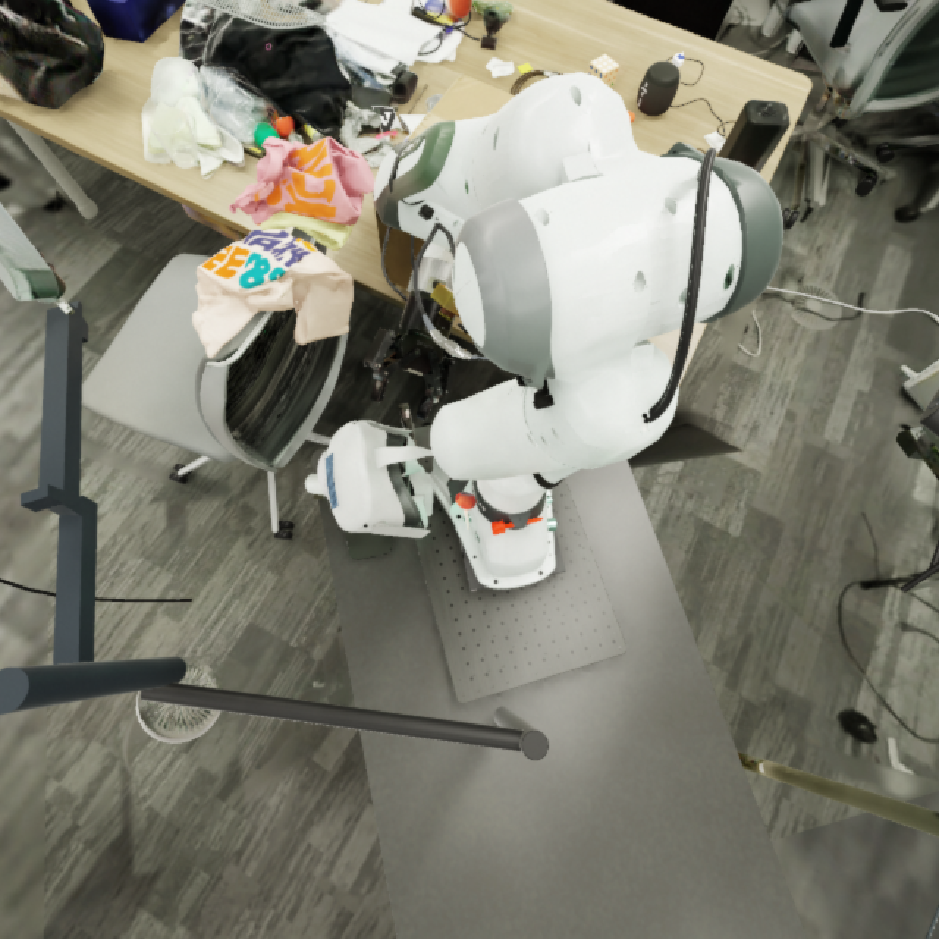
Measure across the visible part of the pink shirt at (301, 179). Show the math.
Actual span: about 11.3 cm
Edges: (301, 143), (301, 215)
Apparent span = 215 - 143 = 72 px
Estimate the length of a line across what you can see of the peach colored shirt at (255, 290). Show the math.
Actual span: about 23.9 cm
Edges: (198, 299), (351, 277)
Apparent span = sqrt((351 - 198)^2 + (299 - 277)^2) = 155 px
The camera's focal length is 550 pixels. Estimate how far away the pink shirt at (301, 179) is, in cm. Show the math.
Distance = focal length * actual span / apparent span = 550 * 11.3 / 72 = 86.3 cm
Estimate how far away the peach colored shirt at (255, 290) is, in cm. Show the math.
Distance = focal length * actual span / apparent span = 550 * 23.9 / 155 = 84.8 cm
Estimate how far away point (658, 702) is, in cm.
94.5
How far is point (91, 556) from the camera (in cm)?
56.7
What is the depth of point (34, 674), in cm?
43.4
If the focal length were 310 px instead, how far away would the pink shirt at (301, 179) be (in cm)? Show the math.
Distance = focal length * actual span / apparent span = 310 * 11.3 / 72 = 48.7 cm
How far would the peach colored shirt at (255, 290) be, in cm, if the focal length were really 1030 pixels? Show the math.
Distance = focal length * actual span / apparent span = 1030 * 23.9 / 155 = 158.8 cm
